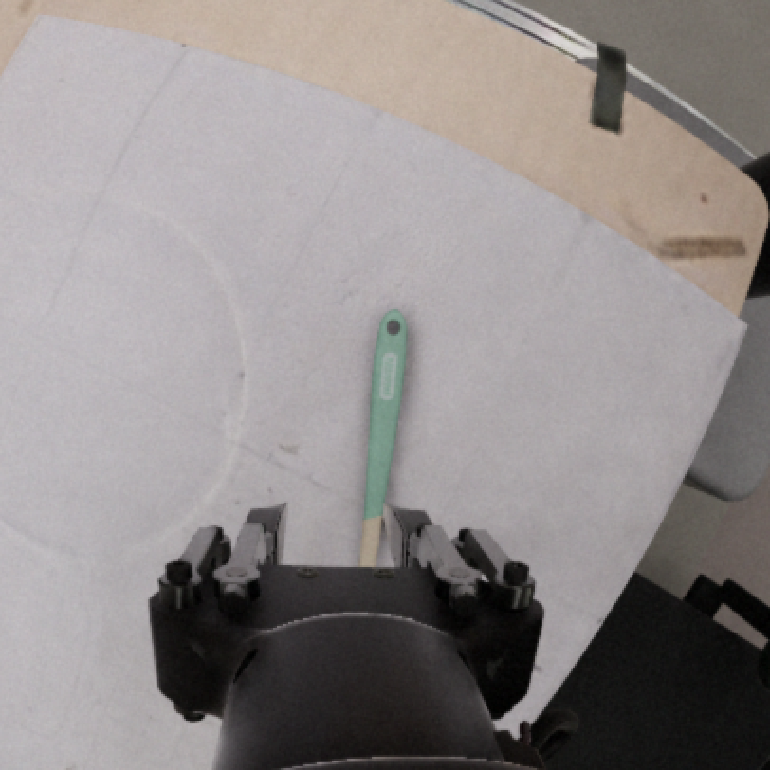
how far till the fingertips are even with the green handled basting brush
a. 0.04 m
b. 0.01 m
c. 0.02 m
Answer:
a.
how far till the fingertips are even with the point at (74,90)
a. 0.08 m
b. 0.13 m
Answer:
a.
how far till the fingertips are even with the point at (294,306)
a. 0.06 m
b. 0.13 m
Answer:
a.
how far till the fingertips are even with the point at (124,226)
a. 0.13 m
b. 0.07 m
Answer:
b.
